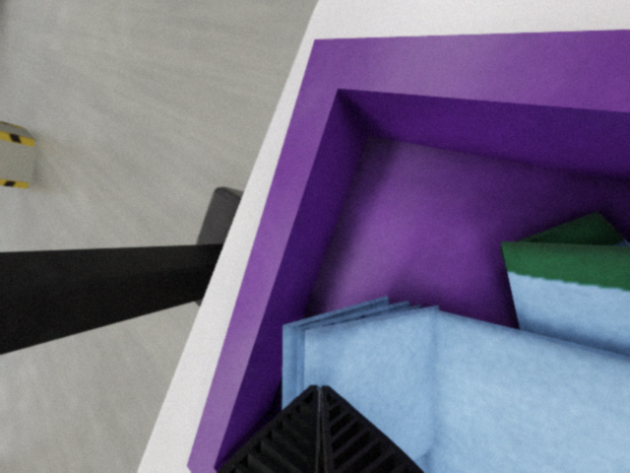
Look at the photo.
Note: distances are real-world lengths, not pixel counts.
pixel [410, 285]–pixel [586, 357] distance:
2.8 inches
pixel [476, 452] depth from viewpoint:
4.4 inches
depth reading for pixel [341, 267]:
6.4 inches
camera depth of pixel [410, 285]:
5.5 inches
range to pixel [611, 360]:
3.3 inches
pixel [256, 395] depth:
6.2 inches
